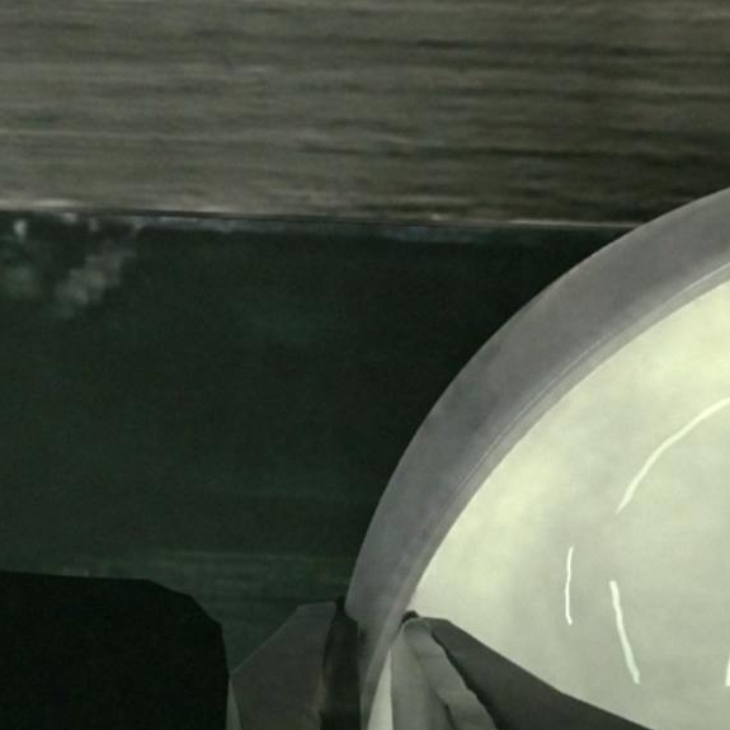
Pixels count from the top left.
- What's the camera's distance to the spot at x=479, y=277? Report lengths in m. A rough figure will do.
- The spot at x=479, y=277 sits 0.15 m from the camera.
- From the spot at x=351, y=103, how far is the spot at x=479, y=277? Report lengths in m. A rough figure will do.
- As the crow flies, the spot at x=351, y=103 to the spot at x=479, y=277 is 0.03 m.
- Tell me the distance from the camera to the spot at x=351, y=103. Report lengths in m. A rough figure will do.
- Relative to the camera, the spot at x=351, y=103 sits at a depth of 0.15 m.
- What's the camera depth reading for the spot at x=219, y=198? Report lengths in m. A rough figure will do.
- From the viewpoint of this photo, the spot at x=219, y=198 is 0.15 m away.
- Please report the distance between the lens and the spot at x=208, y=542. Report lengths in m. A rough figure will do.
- The spot at x=208, y=542 is at a depth of 0.16 m.
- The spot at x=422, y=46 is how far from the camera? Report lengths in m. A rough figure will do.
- The depth of the spot at x=422, y=46 is 0.15 m.
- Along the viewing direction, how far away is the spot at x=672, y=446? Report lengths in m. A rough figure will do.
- The spot at x=672, y=446 is at a depth of 0.15 m.
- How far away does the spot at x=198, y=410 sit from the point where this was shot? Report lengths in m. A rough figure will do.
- The spot at x=198, y=410 lies at roughly 0.16 m from the camera.
